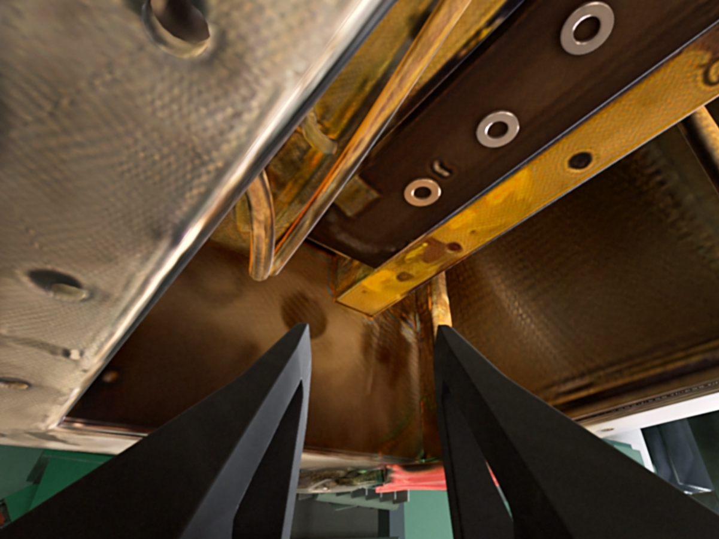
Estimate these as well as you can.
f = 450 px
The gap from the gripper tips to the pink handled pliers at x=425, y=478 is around 277 mm.
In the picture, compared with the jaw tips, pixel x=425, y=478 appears lower.
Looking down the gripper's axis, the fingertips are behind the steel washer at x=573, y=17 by 141 mm.
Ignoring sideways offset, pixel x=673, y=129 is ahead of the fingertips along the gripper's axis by 244 mm.
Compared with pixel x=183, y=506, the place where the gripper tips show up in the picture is higher.
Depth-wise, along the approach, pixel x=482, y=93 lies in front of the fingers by 159 mm.
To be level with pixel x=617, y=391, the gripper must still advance 110 mm.
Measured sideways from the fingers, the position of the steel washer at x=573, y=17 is 91 mm to the right.
